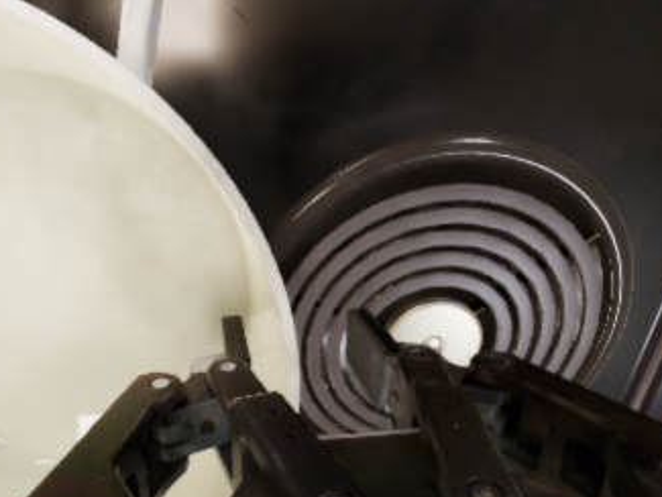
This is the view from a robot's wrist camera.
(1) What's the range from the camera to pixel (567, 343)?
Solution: 28.6 cm
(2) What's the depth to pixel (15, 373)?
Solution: 21.6 cm
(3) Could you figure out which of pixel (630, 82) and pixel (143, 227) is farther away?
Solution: pixel (630, 82)
